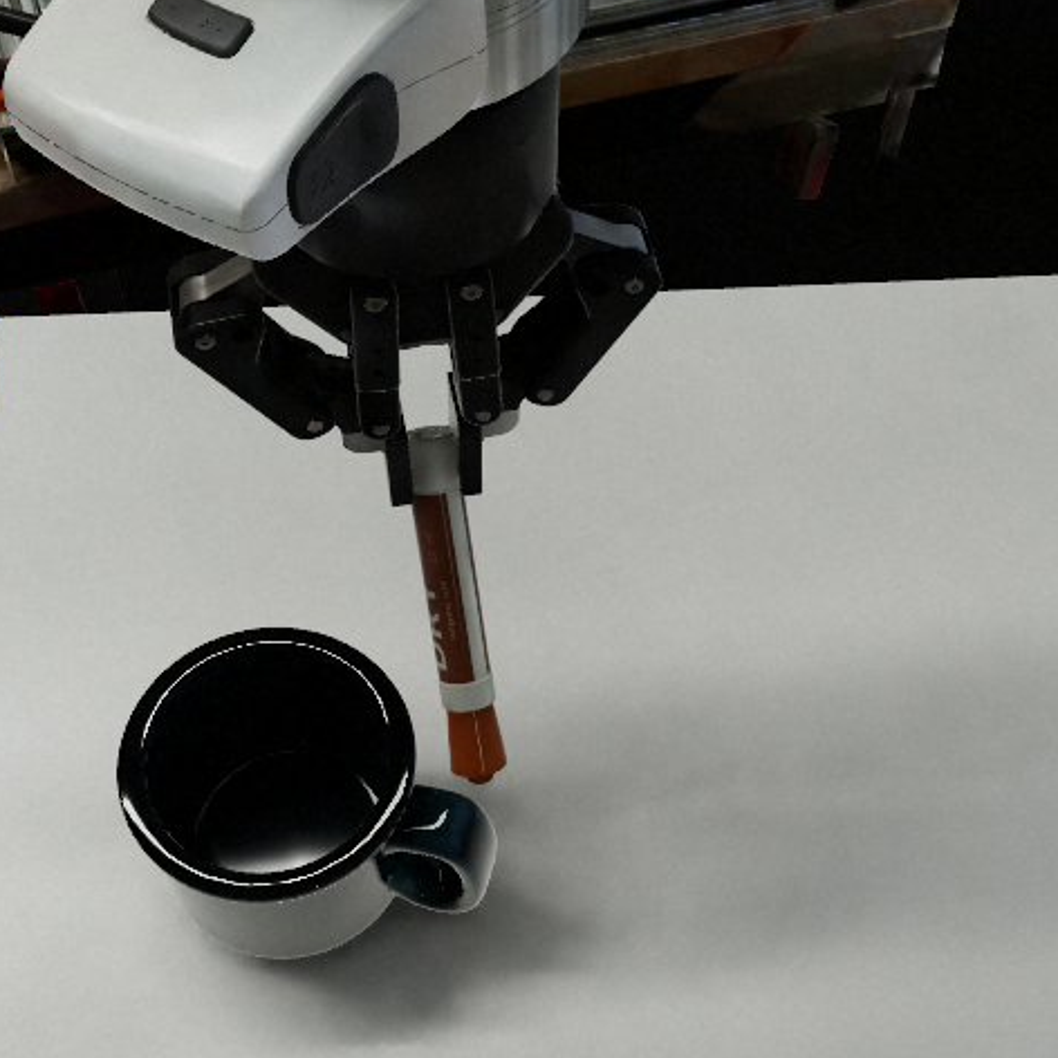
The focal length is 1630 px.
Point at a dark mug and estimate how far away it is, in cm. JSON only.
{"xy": [310, 819], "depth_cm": 64.6}
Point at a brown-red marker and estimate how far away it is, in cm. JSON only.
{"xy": [433, 507], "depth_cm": 50.6}
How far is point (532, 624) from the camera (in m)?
0.712
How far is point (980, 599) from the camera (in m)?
0.738
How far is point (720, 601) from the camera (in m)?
0.726
